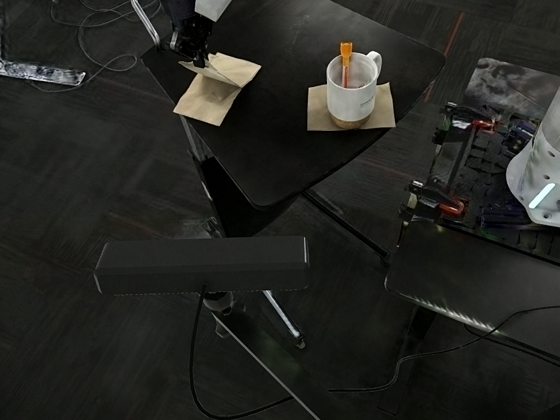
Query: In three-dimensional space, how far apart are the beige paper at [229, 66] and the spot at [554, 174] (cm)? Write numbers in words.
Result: Sixty-five centimetres.
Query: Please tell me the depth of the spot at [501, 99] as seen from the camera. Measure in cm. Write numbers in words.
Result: One hundred ten centimetres.
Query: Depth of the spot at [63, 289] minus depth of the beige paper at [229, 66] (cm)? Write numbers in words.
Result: Eighty-seven centimetres.
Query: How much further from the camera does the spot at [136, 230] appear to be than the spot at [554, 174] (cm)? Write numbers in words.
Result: One hundred twenty-three centimetres.
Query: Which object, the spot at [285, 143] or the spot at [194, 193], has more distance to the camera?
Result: The spot at [194, 193].
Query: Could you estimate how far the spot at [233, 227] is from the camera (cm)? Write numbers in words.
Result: One hundred seventy-four centimetres.
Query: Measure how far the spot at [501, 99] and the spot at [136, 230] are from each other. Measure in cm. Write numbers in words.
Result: One hundred forty-five centimetres.
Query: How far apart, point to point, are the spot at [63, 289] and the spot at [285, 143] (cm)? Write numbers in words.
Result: One hundred thirty-four centimetres.
